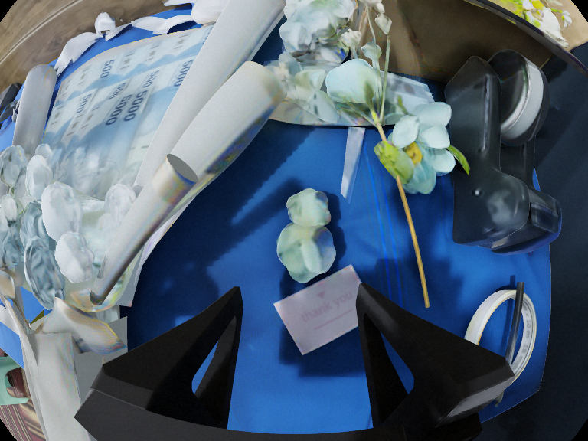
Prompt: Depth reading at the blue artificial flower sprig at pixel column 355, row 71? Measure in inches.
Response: approx. 6 inches

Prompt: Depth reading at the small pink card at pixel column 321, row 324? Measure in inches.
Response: approx. 6 inches

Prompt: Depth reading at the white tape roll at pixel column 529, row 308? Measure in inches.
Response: approx. 5 inches

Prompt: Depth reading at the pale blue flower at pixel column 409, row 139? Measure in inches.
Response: approx. 6 inches

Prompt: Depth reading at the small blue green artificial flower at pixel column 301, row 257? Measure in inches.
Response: approx. 5 inches

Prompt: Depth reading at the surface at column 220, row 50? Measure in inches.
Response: approx. 6 inches

